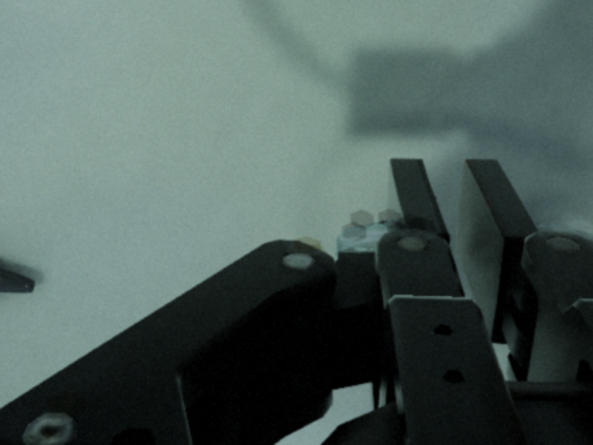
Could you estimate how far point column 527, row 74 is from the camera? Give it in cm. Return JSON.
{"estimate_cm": 23.8}
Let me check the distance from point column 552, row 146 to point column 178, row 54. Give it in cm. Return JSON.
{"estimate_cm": 11.9}
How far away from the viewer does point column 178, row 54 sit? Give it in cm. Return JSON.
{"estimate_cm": 23.5}
